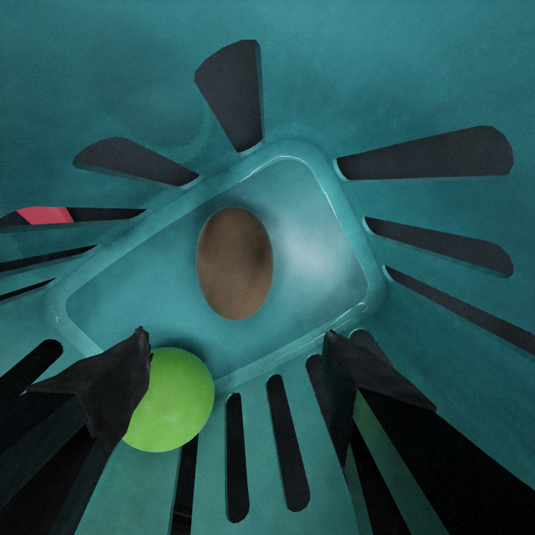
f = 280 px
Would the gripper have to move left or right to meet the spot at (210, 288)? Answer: left
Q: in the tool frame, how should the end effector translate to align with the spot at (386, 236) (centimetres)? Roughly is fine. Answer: right by 8 cm; up by 2 cm
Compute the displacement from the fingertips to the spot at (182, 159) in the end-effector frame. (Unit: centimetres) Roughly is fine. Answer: left by 2 cm; up by 6 cm; forward by 2 cm
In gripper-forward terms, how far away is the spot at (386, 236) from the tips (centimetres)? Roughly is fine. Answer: 7 cm
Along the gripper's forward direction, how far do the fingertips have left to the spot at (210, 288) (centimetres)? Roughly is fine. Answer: 4 cm
